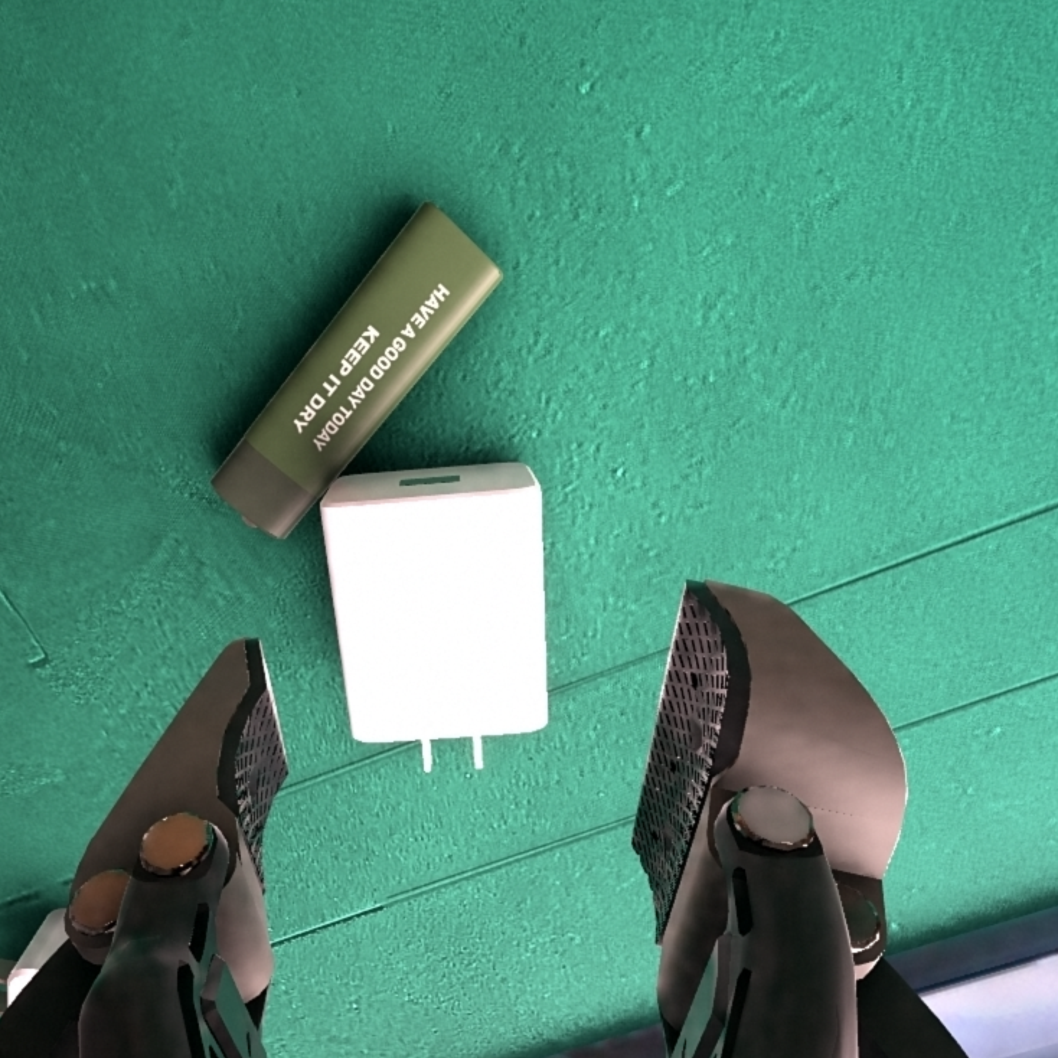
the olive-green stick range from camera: 169 mm
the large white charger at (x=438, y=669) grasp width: 47 mm
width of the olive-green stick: 22 mm
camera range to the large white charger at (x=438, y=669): 169 mm
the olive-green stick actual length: 80 mm
